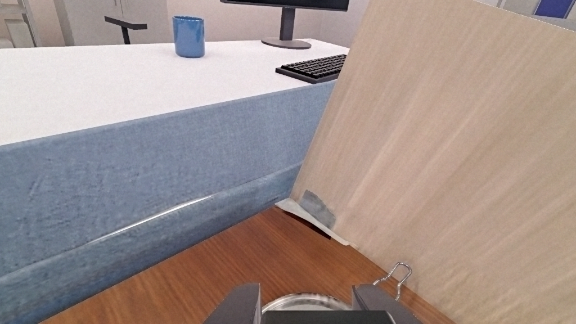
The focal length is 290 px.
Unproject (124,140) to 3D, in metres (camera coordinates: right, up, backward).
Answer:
(-0.132, 0.017, -0.235)

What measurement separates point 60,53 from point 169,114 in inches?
25.90

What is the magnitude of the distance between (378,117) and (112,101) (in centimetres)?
44.8

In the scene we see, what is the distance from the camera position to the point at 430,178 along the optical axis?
0.209 meters

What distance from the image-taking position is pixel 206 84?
611 millimetres

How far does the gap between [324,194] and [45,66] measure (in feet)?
2.158

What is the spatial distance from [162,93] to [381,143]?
0.449 metres

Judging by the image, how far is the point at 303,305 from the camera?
7.92 inches

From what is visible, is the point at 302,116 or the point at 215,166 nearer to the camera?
the point at 215,166

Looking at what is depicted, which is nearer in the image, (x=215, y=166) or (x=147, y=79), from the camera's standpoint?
(x=215, y=166)

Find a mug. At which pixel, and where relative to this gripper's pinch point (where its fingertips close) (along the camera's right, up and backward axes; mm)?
[182, 28], offset (-279, 406, -617)

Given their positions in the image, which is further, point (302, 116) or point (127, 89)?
point (127, 89)

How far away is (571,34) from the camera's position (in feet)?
0.456

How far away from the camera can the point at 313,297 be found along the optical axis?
7.92 inches

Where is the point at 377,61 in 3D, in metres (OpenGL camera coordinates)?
(0.065, 0.073, -0.212)

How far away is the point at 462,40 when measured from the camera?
0.171m

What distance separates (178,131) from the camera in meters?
0.265

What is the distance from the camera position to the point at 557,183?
0.522 ft
